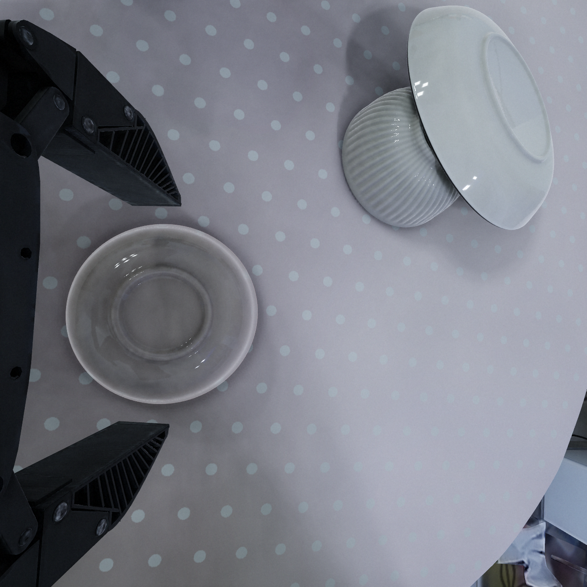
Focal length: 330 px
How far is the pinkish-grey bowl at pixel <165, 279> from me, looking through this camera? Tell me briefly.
18.1 centimeters.
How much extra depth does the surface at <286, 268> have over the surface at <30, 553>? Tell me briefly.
Depth difference is 18.8 centimeters.
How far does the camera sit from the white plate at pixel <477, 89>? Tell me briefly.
The camera is 24.0 centimeters from the white plate at pixel <477, 89>.
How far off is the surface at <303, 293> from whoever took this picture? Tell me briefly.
Somewhere near 27.9 centimeters.
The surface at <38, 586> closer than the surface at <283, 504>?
Yes.
